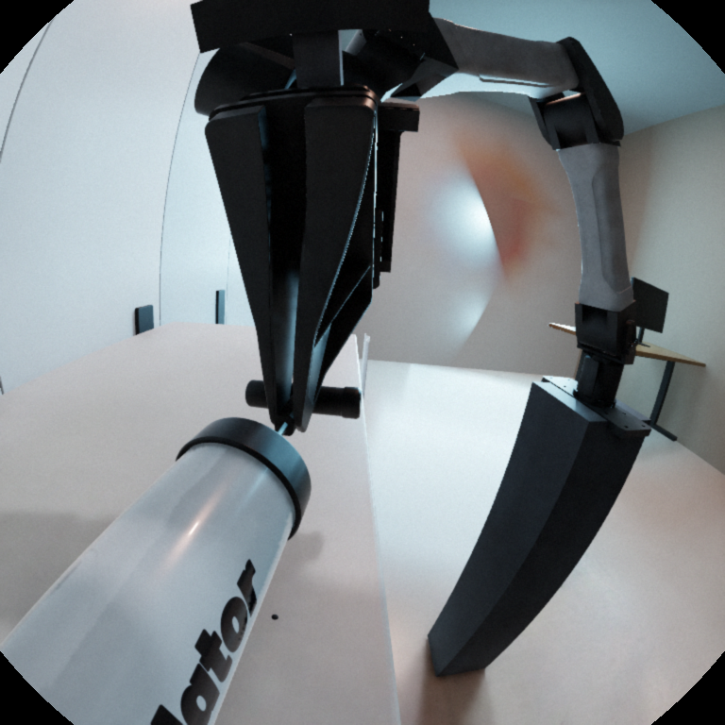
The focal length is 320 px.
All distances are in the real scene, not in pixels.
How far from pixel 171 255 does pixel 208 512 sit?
688 millimetres

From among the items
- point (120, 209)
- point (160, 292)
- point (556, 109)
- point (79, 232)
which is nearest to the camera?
point (556, 109)

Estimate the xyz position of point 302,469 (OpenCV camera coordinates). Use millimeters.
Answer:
(-16, 28, 79)

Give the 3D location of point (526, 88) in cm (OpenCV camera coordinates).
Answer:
(15.7, -26.3, 19.7)

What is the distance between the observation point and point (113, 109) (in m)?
0.262

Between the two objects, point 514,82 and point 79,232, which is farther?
point 79,232

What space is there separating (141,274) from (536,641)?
133.7 cm

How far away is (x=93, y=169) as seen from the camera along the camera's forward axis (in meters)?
0.279

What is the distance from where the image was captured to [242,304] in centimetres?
109.7

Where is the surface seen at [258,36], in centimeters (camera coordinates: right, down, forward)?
(-4.0, -12.5, 7.1)

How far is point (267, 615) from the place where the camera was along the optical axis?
0.090 meters

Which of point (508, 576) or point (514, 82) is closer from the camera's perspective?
point (514, 82)

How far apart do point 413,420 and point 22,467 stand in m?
2.009

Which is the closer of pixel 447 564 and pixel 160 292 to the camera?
pixel 160 292

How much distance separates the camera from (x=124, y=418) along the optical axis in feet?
0.676

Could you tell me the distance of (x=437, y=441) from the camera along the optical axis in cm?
177.6

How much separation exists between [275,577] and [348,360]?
13.43 inches

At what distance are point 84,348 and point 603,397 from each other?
73.2 centimetres

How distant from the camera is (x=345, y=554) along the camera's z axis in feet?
0.418

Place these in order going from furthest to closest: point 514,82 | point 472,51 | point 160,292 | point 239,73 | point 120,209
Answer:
1. point 160,292
2. point 120,209
3. point 514,82
4. point 472,51
5. point 239,73

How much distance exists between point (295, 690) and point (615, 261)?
1.428 feet

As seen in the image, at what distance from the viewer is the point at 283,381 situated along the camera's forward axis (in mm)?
128

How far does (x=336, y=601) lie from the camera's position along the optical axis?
102 mm
